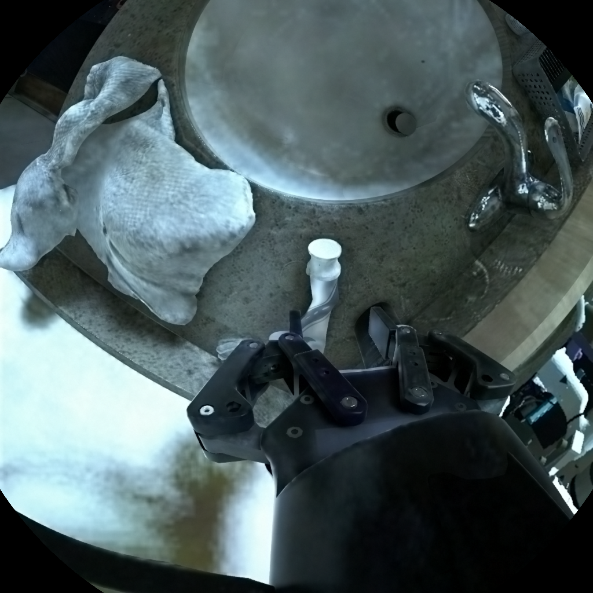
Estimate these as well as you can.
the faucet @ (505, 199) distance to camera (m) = 0.19
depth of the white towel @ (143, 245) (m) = 0.17
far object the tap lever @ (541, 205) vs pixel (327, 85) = pixel (327, 85)
